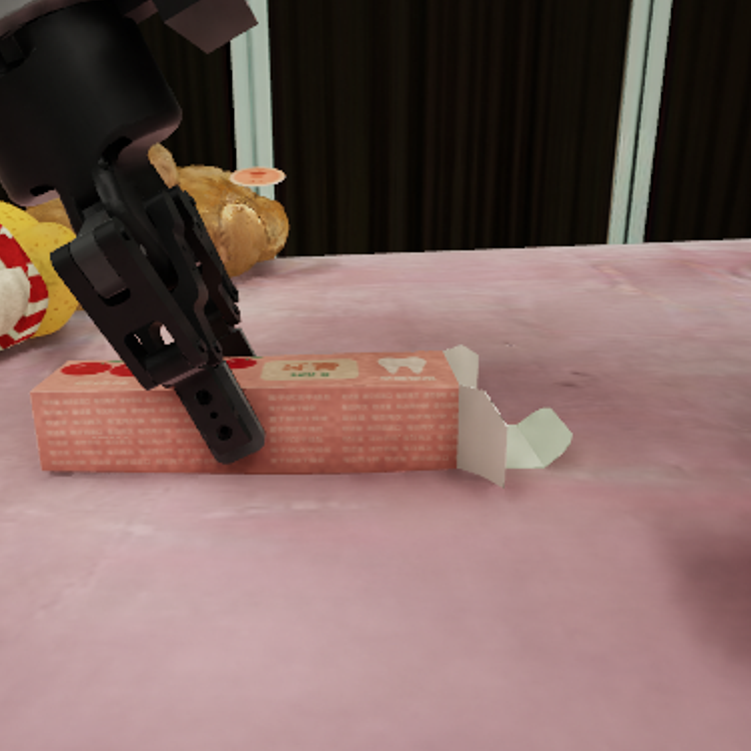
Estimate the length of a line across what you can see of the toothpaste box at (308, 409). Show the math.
Real span ≈ 22.4 cm
Opposite edges: (30, 399), (560, 419)
Span in the image = √((560 - 30)² + (419 - 399)²) = 530 px
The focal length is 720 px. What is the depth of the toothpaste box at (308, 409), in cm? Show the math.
Distance from the camera = focal length × real span / span in the image = 720 × 22.4 / 530 = 30.4 cm
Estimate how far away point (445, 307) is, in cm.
54.6
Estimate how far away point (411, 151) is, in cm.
112.7
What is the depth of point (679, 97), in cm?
102.0
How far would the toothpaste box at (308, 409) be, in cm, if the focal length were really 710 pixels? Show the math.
Distance from the camera = focal length × real span / span in the image = 710 × 22.4 / 530 = 30.0 cm
